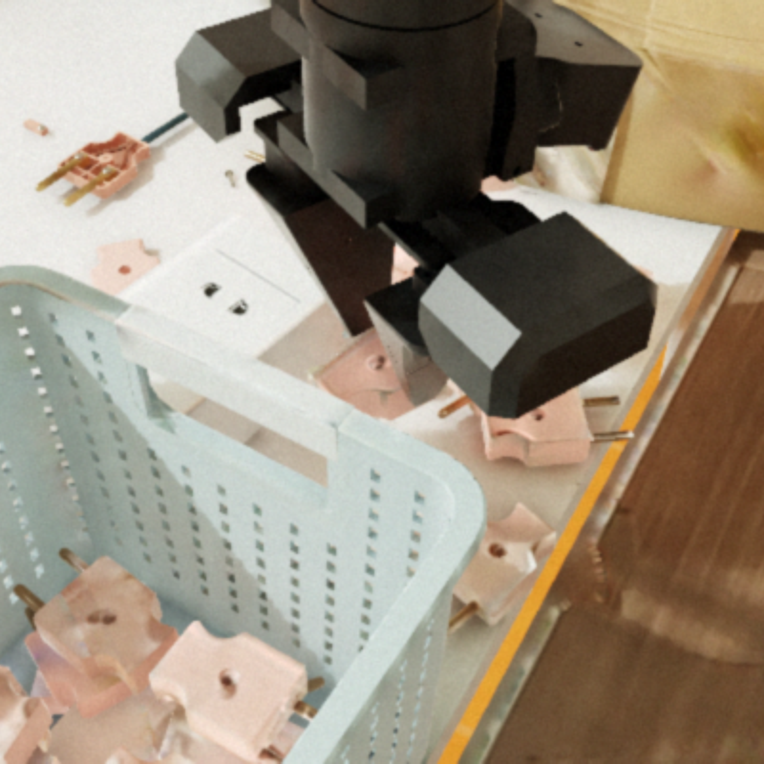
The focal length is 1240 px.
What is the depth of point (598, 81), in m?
0.391
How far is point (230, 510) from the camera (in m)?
0.406
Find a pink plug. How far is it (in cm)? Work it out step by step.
Location: (224, 703)
Edge pixels: (170, 649), (286, 721)
Span in pixels = √((286 - 170)² + (721 - 649)²) = 137 px
Real span ≈ 4.3 cm
Distance = focal length × real span / span in pixels = 1240 × 4.3 / 137 = 38.9 cm
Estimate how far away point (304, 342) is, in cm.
51.7
